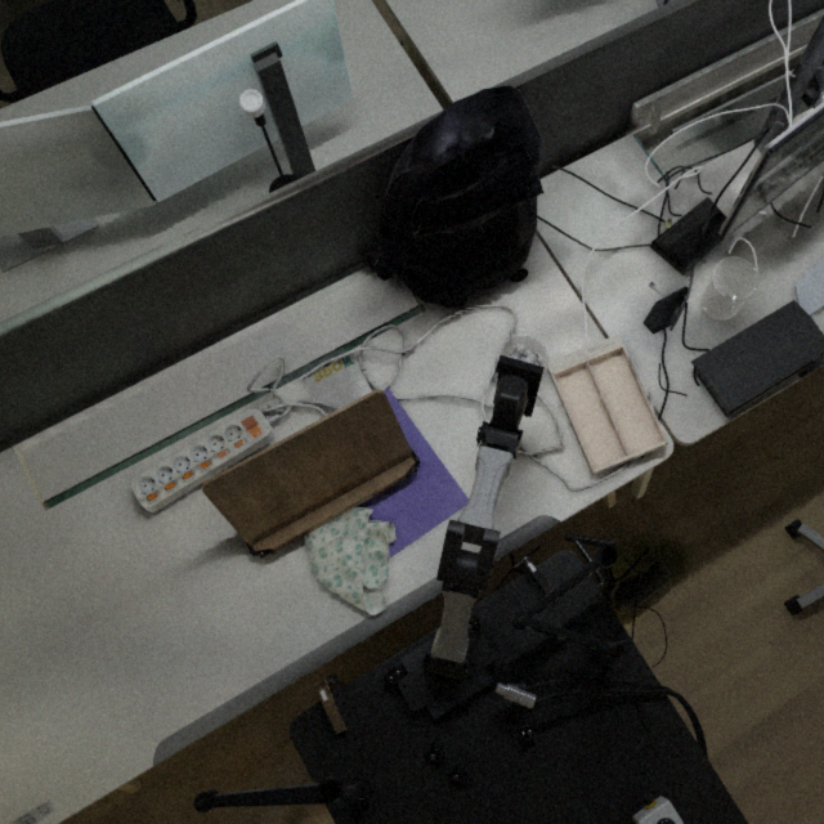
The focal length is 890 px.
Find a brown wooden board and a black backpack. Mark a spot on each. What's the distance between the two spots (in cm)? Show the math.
Brown wooden board: at (286, 492), depth ≈ 183.1 cm
Black backpack: at (469, 227), depth ≈ 182.9 cm
Gap across the image ≈ 66.5 cm
Depth gap = 183.1 − 182.9 = 0.2 cm
Distance = √(gap across the image² + depth gap²) = √(66.5² + 0.2²) = 66.5 cm
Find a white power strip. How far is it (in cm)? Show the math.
Location: (225, 439)
Edges: (137, 499), (278, 414)
Apparent span = √((278 − 137)² + (499 − 414)²) = 165 px
Actual span ≈ 34.0 cm
Distance from the camera = focal length × actual span ÷ apparent span = 890 × 34.0 ÷ 165 = 183.4 cm
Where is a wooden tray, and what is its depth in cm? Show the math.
Location: (598, 420)
Edges: (583, 349), (630, 460)
Apparent span = √((630 − 583)² + (460 − 349)²) = 121 px
Actual span ≈ 28.0 cm
Distance from the camera = focal length × actual span ÷ apparent span = 890 × 28.0 ÷ 121 = 206.0 cm
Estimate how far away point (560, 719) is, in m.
1.829
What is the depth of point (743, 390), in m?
2.025
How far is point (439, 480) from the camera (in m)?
1.977
